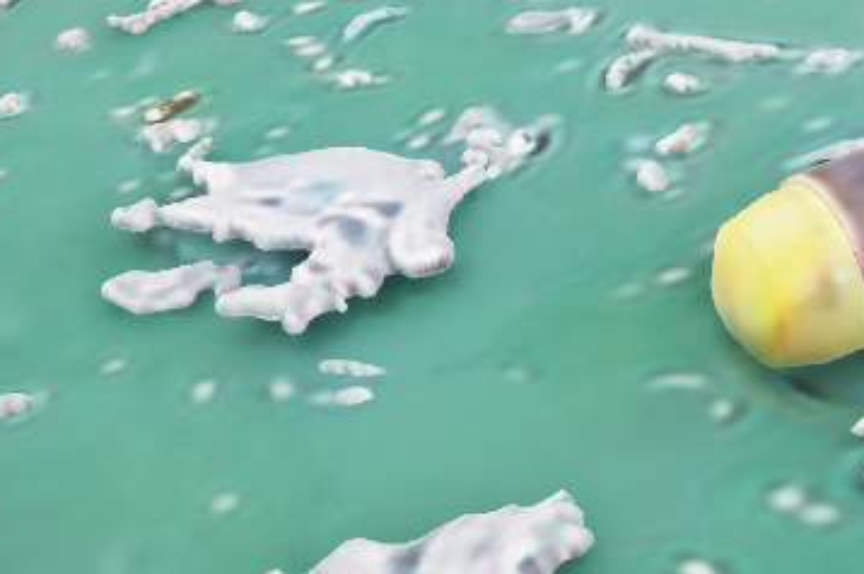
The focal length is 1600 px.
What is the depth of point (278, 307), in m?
0.252
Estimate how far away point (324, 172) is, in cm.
28.0
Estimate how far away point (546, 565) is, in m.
0.211
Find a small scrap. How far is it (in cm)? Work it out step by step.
Location: (136, 300)
Opposite edges: (104, 297), (241, 278)
Size in the image = √((241 - 104)² + (297 - 278)²) = 138 px
True size ≈ 2.4 cm
Depth = focal length · true size / size in the image = 1600 · 2.4 / 138 = 27.8 cm
